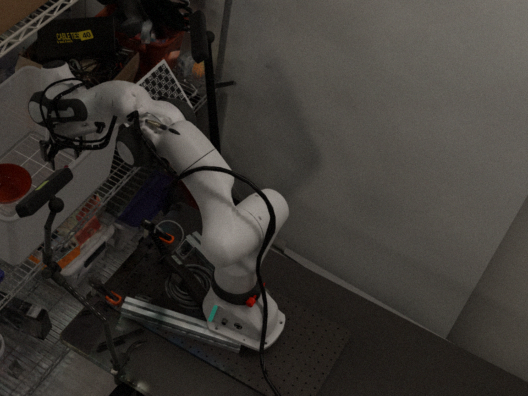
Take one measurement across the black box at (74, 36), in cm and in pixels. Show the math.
Physical size ≈ 25.0 cm
Edge pixels: (37, 42), (114, 31)
Size in the image = √((114 − 37)² + (42 − 31)²) = 78 px
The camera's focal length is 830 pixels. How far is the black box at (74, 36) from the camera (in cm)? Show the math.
Depth = focal length × physical size / size in the image = 830 × 25.0 / 78 = 266.0 cm
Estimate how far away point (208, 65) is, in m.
2.133
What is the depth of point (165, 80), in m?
2.820
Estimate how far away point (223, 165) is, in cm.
195.2
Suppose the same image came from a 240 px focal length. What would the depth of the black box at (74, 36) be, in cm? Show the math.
Depth = focal length × physical size / size in the image = 240 × 25.0 / 78 = 76.9 cm
